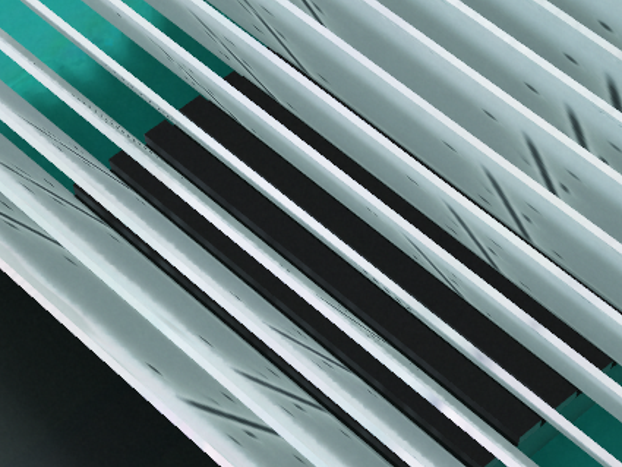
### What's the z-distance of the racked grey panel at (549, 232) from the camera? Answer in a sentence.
The camera is 42.8 centimetres from the racked grey panel at (549, 232).

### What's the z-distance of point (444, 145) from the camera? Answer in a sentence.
The camera is 42.3 centimetres from point (444, 145).

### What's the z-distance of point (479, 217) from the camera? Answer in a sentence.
The camera is 37.1 centimetres from point (479, 217).

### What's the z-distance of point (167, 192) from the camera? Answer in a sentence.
The camera is 49.7 centimetres from point (167, 192).

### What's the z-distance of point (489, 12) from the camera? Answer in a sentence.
The camera is 44.7 centimetres from point (489, 12).

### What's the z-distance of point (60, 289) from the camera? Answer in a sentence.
The camera is 39.9 centimetres from point (60, 289).

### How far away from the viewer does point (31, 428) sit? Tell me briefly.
Looks like 47.0 centimetres.

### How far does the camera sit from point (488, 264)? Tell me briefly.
Around 48.9 centimetres.

